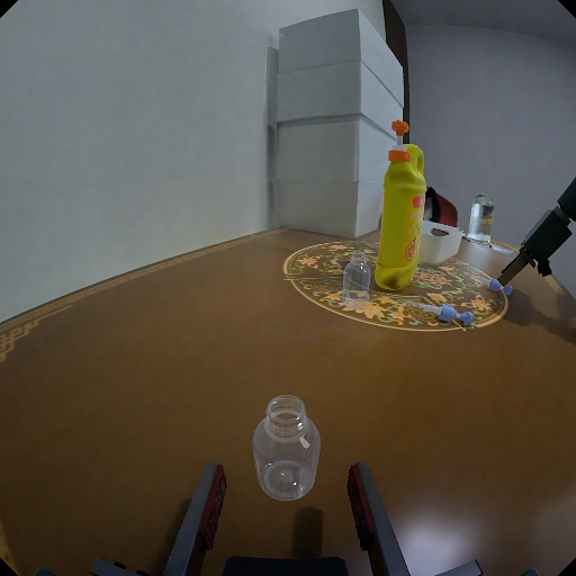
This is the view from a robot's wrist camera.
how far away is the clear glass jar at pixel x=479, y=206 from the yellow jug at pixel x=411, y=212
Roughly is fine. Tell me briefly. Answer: It comes to 61 cm.
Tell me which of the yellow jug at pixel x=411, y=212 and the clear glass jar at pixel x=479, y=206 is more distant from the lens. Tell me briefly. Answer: The farther one is the clear glass jar.
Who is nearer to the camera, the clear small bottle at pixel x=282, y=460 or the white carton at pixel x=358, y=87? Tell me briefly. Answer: The clear small bottle sits closer.
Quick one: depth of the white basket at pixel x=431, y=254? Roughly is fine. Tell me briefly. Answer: The white basket at pixel x=431, y=254 sits about 50 cm away.
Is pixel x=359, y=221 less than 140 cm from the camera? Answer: yes
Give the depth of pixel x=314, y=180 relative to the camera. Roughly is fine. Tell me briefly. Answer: The camera is 73 cm from pixel x=314, y=180.
